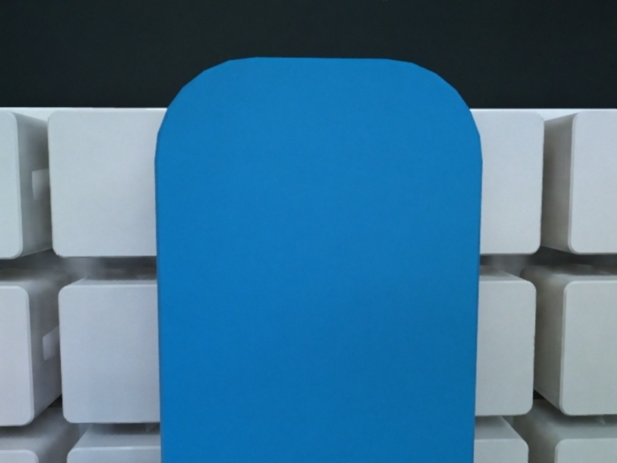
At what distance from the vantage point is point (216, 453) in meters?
0.05

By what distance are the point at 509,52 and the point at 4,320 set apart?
132 mm

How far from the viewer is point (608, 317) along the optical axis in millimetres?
105

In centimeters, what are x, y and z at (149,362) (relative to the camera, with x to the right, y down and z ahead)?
(-3.0, 2.5, 10.3)

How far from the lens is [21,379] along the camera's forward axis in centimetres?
10.2

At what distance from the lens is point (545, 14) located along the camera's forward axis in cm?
14.1

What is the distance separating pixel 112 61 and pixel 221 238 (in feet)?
0.36

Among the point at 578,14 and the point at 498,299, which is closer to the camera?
the point at 498,299

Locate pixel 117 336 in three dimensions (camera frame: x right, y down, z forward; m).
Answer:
(-0.036, 0.020, 0.102)

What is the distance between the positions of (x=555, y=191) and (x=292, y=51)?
2.86 inches

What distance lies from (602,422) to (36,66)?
6.14 inches

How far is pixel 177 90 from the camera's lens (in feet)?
0.46

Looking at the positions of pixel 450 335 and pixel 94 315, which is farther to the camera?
pixel 94 315

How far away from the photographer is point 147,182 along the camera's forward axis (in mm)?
99

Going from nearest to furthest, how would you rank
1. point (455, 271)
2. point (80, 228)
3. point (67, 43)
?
point (455, 271)
point (80, 228)
point (67, 43)

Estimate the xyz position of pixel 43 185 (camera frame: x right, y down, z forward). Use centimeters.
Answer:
(-5.2, -0.9, 10.7)

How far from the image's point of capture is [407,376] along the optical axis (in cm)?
5.0

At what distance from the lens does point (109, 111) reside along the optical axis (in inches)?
3.85

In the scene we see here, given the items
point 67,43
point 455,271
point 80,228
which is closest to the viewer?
point 455,271

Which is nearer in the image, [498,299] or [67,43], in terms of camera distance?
[498,299]

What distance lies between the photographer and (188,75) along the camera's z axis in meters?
0.14

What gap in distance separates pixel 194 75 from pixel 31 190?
0.176 ft

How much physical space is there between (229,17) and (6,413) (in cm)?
10.2
